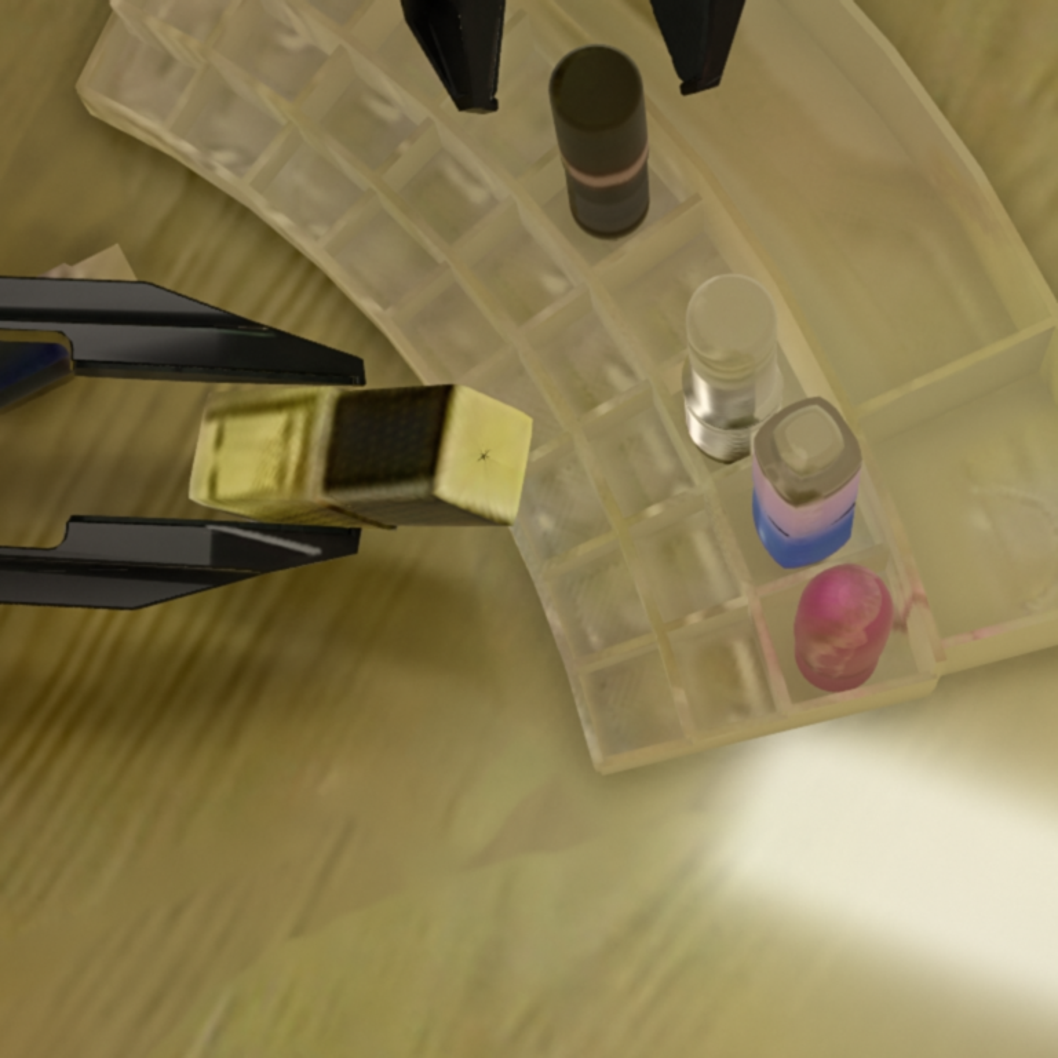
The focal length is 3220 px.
[INFO] distance from the rectangular lipstick located at (x=412, y=456) to the silver lipstick located at (x=734, y=310): 3 inches
[INFO] farther object (the black lipstick located at (x=605, y=201) | the rectangular lipstick located at (x=412, y=456)): the black lipstick
[INFO] viewer distance to the pink blue lipstick located at (x=801, y=462): 24 inches
